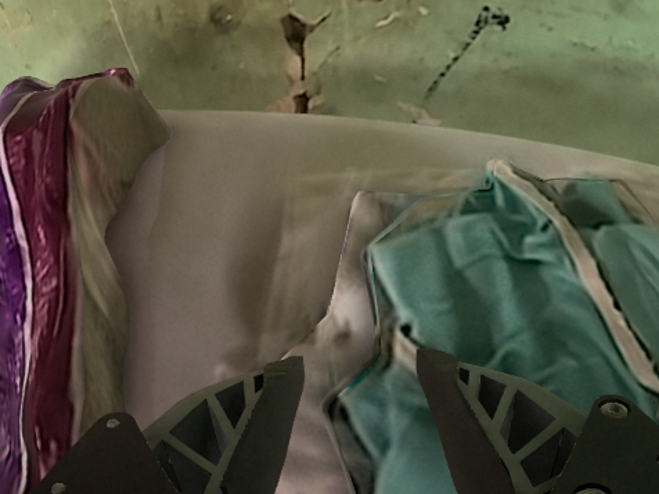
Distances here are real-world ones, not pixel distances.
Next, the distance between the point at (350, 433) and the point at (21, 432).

About 4.9 inches, straight-line.

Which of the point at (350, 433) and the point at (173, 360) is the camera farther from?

The point at (173, 360) is further.

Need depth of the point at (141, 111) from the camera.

Estimated at 8.8 inches.

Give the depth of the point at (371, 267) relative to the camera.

It's roughly 6.0 inches from the lens.

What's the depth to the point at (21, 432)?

4.1 inches, roughly.

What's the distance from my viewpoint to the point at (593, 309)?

That's 5.1 inches.

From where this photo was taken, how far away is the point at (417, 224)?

The depth is 6.4 inches.

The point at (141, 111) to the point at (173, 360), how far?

Around 6.2 inches, point to point.

